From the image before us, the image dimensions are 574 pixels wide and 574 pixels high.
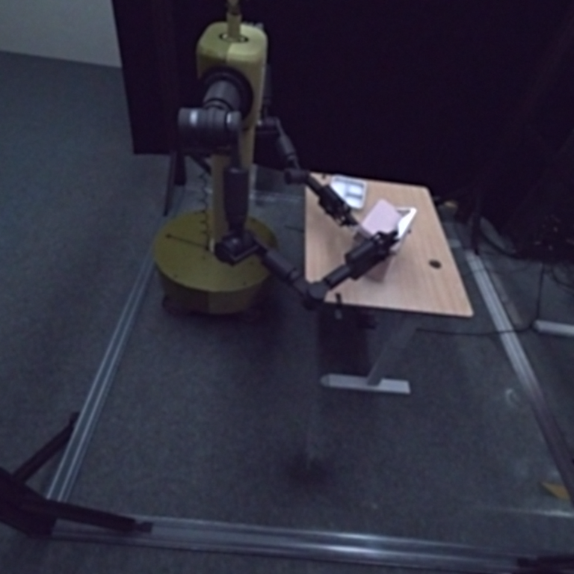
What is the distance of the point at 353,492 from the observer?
1.48 meters

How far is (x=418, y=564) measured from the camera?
4.371ft

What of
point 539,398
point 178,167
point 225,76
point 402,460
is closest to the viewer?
point 225,76

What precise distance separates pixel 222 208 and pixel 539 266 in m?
2.22

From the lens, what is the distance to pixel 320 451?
1.57 m

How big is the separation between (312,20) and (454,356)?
212.0 centimetres

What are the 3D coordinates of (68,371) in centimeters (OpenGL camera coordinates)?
(-96.4, -37.1, -167.1)

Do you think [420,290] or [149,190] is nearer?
[420,290]

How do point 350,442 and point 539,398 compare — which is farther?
point 539,398

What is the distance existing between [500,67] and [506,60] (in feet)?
0.15

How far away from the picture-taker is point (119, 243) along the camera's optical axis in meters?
2.23

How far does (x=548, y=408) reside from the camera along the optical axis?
71.39 inches

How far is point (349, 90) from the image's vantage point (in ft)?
8.34

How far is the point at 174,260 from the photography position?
66.94 inches

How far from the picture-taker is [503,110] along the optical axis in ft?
8.01

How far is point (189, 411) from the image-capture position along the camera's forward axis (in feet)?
5.30

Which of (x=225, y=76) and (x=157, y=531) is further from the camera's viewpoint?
(x=157, y=531)

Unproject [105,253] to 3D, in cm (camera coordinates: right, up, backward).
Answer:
(-103.4, 19.0, -216.2)

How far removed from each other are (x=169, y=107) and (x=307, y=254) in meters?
1.45

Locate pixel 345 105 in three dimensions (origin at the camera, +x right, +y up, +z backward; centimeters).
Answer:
(40.4, 124.7, -260.9)

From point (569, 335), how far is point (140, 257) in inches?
97.55

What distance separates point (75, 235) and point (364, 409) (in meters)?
1.88

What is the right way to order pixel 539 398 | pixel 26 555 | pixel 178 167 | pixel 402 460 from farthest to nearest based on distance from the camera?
pixel 178 167
pixel 539 398
pixel 402 460
pixel 26 555
